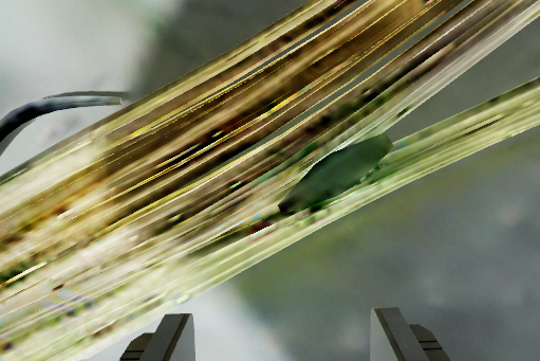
Question: how far to strafe and how far to raise or lower to aim at the spot at pixel x=521, y=109
1) 0.09m to the left, 0.06m up
2) 0.09m to the right, 0.06m up
3) 0.09m to the left, 0.06m down
4) 0.09m to the right, 0.06m down
Answer: 2

Question: What three-part shift, in the hand's frame, reaches the spot at pixel x=50, y=212?
1) 0.08m to the right, 0.03m down, 0.06m forward
2) 0.08m to the right, 0.03m up, 0.06m forward
3) 0.08m to the left, 0.03m down, 0.06m forward
4) 0.08m to the left, 0.03m up, 0.06m forward
Answer: 4

Question: In the gripper's own frame, what's the up/down move from the current aim to the spot at pixel x=292, y=42?
1) 0.08m up
2) 0.08m down
Answer: 1

Question: What is the forward (approach-axis) distance from the jaw tips to the spot at pixel x=521, y=109?
1) 0.07m
2) 0.11m
Answer: 1

Question: By how much should the gripper move forward to bring its tips level with the spot at pixel x=292, y=42?
1) 0.02m
2) 0.06m
3) 0.01m
4) 0.03m
Answer: 2

